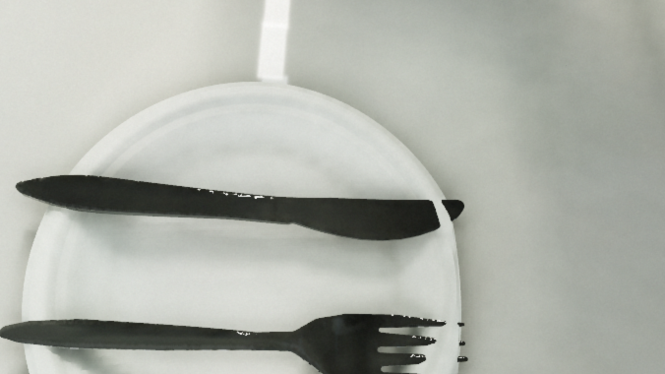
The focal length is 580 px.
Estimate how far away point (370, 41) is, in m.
0.27
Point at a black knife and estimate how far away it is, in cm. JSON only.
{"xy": [99, 189], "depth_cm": 20.5}
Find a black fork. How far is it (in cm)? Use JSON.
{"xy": [330, 344], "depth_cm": 19.2}
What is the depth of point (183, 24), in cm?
26.4
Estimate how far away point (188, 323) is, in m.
0.20
